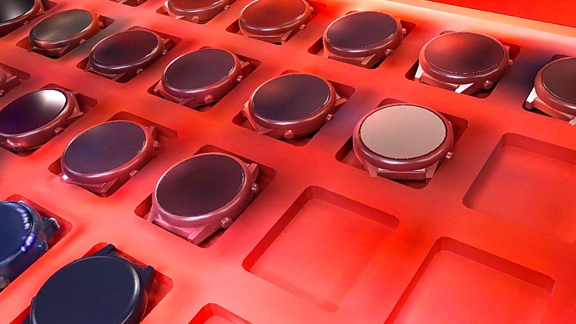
Where along the depth axis is the spot at column 520, row 300, counting from the camera, in cm? Format: JSON -> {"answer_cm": 24.6}
Range to the watch near column 72, row 30, in cm? Format: JSON -> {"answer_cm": 43.4}
closest to cam between the spot at column 371, row 93 and the spot at column 211, row 249? Format: JSON -> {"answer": "spot at column 211, row 249"}
